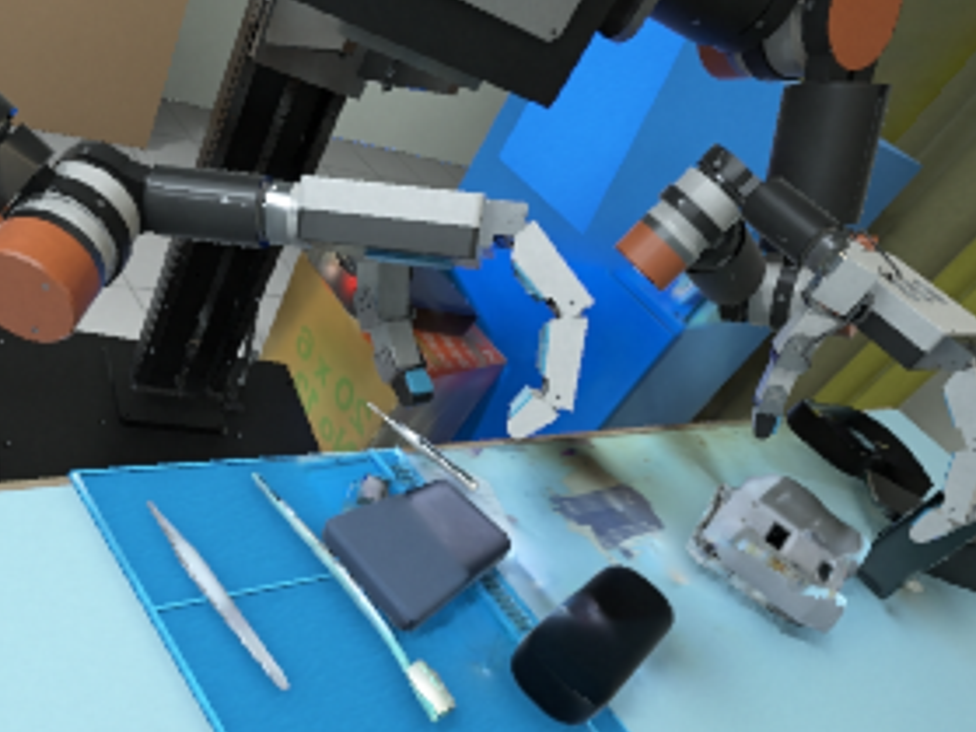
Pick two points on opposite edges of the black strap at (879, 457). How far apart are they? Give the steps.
Actual size ≈ 20.0 cm
Endpoints: (793, 406), (930, 488)
Size in the image = √((930 − 793)² + (488 − 406)²) = 160 px
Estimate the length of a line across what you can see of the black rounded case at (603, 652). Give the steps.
Actual size ≈ 5.9 cm
Endpoints: (556, 605), (629, 678)
Size in the image = √((629 − 556)² + (678 − 605)²) = 103 px
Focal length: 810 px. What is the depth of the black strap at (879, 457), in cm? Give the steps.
Depth = focal length × actual size ÷ size in the image = 810 × 20.0 ÷ 160 = 101.2 cm
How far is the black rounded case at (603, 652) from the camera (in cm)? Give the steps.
Depth = focal length × actual size ÷ size in the image = 810 × 5.9 ÷ 103 = 46.4 cm
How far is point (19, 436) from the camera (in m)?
1.112
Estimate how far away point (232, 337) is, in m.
1.215
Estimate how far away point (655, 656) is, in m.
0.572
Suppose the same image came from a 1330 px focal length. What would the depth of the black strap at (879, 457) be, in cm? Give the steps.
Depth = focal length × actual size ÷ size in the image = 1330 × 20.0 ÷ 160 = 166.2 cm
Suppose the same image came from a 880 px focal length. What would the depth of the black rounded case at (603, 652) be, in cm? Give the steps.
Depth = focal length × actual size ÷ size in the image = 880 × 5.9 ÷ 103 = 50.4 cm
